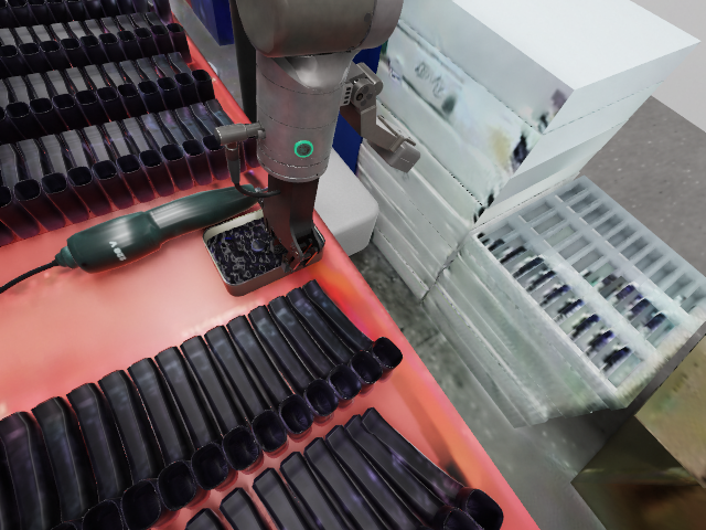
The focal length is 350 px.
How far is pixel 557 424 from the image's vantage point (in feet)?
3.75

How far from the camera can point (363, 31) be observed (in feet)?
0.63

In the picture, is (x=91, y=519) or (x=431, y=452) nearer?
(x=91, y=519)

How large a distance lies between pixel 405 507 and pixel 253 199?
0.38 m

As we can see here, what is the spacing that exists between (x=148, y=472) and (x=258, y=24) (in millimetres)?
345

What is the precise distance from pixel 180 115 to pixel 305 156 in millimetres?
387

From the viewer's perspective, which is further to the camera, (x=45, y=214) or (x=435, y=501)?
(x=45, y=214)

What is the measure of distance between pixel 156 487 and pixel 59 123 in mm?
476

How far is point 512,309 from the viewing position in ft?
2.97

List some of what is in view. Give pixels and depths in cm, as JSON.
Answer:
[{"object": "electric screwdriver", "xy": [174, 222], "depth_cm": 40.2}, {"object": "white stacked trays", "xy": [468, 216], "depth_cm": 91.5}, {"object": "white compartment tray", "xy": [642, 246], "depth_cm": 103.1}]

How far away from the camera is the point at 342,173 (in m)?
1.21

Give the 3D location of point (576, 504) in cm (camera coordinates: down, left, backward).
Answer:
(70.9, -66.3, -102.8)

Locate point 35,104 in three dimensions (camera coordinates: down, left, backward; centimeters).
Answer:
(-21.2, 41.8, -45.6)

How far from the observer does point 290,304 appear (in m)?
0.40

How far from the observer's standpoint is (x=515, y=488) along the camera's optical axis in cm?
102.6

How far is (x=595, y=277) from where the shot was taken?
928mm

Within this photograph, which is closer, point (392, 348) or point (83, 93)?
point (392, 348)

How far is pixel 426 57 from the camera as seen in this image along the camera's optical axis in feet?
2.67
